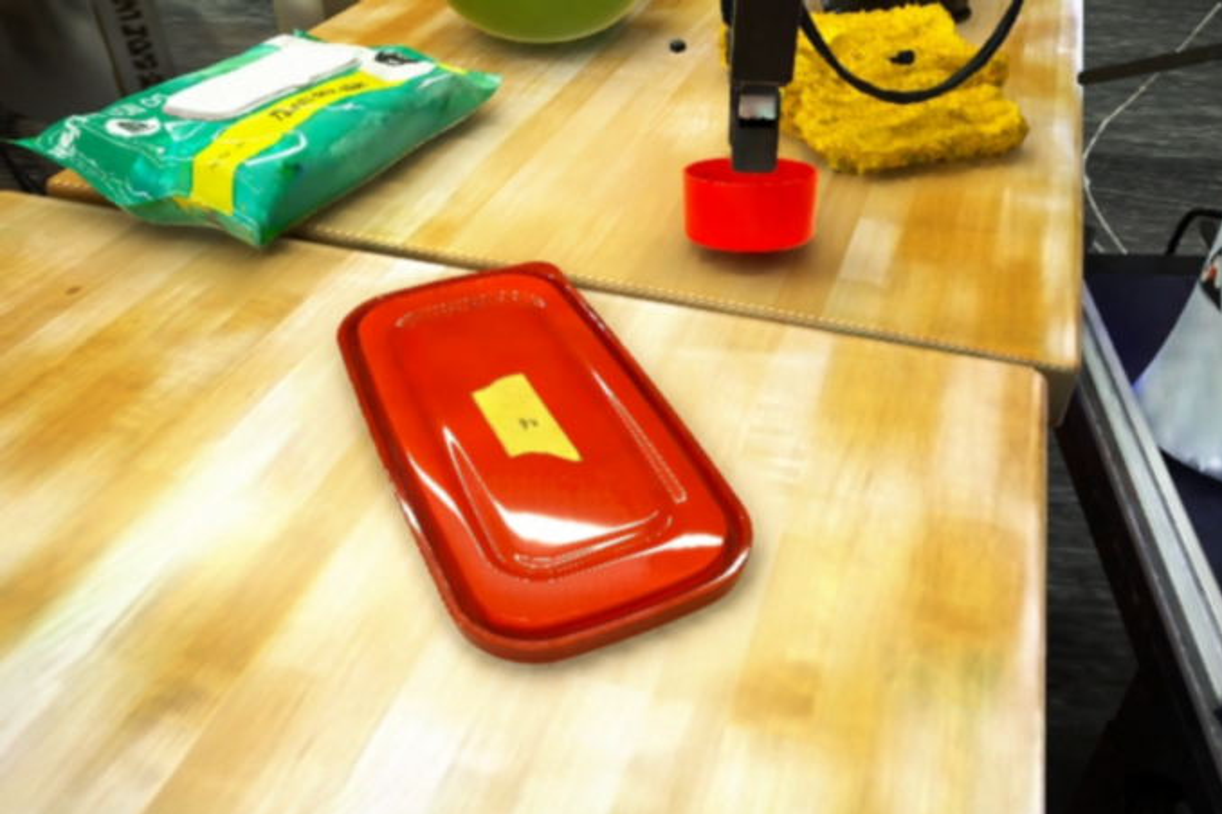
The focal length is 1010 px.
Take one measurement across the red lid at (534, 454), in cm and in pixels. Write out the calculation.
True size ≈ 12.1 cm
Edges: (403, 513), (664, 397)
Size in the image = √((664 - 403)² + (513 - 397)²) = 286 px
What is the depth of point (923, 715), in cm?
32.8
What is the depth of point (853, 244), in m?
0.56
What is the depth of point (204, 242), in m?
0.55
